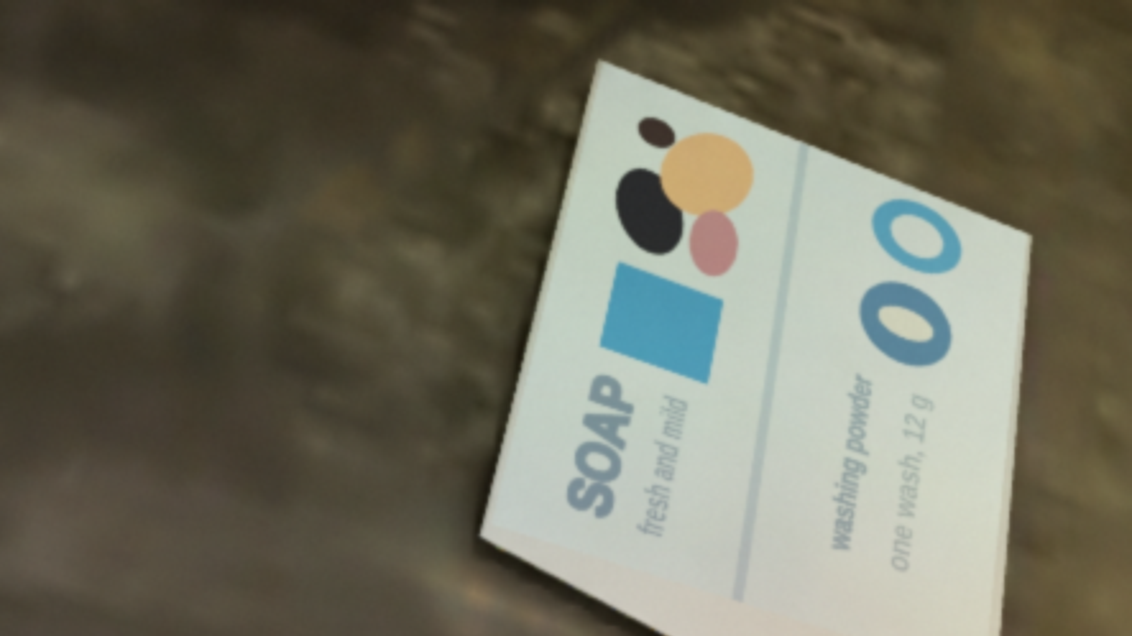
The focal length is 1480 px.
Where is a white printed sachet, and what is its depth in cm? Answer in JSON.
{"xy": [670, 420], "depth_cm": 26.7}
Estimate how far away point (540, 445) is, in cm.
25.8
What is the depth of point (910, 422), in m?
0.281
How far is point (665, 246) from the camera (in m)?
0.286
